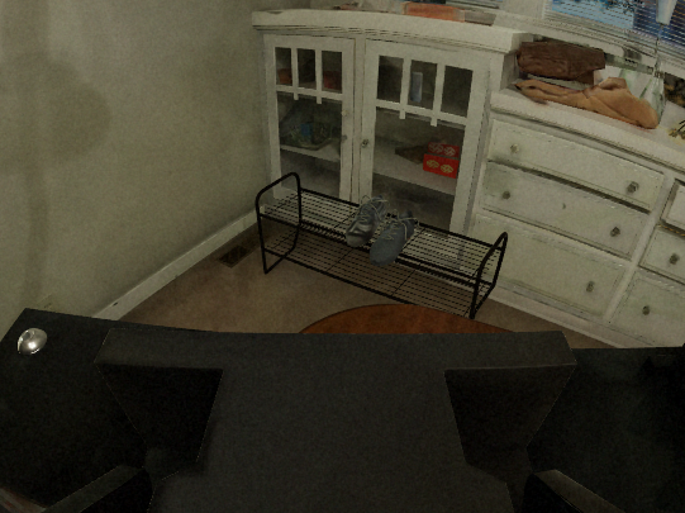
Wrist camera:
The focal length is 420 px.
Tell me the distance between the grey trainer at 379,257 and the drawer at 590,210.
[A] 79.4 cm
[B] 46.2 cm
A
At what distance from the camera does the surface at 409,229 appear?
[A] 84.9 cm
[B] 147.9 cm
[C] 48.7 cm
B
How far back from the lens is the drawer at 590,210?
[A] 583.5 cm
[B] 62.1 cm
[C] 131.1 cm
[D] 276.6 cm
C
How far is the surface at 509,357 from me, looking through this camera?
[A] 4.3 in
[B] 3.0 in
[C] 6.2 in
B
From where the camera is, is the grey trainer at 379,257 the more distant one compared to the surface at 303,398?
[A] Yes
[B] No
A
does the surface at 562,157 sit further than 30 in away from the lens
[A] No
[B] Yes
B
